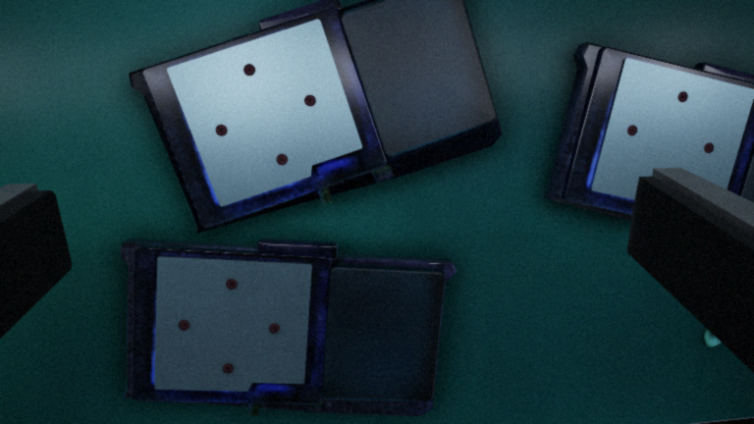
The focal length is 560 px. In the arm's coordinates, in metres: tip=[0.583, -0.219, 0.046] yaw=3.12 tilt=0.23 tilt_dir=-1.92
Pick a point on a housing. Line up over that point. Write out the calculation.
Housing: at (323, 86)
Going straight down, the gripper lands at: (329, 162)
Gap right in the picture ~ -0.002 m
Gap up in the picture ~ 0.027 m
Picture right, in the arm's axes = (cos(yaw), sin(yaw)) = (cos(3.12), sin(3.12)) = (-1.000, 0.022)
Picture up, in the arm's axes = (-sin(yaw), cos(yaw)) = (-0.022, -1.000)
Move = gap right * picture right + gap up * picture up = -0.002 * (-1.000, 0.022) + 0.027 * (-0.022, -1.000) = (0.001, -0.027) m
New position = tip + move = (0.583, -0.219) + (0.001, -0.027) = (0.584, -0.246) m
Distance to move = sqrt(0.001**2 + (-0.027)**2) = 0.027 m
Lined up before moving (within 0.02 m)? 0.027 >= 0.02, so no
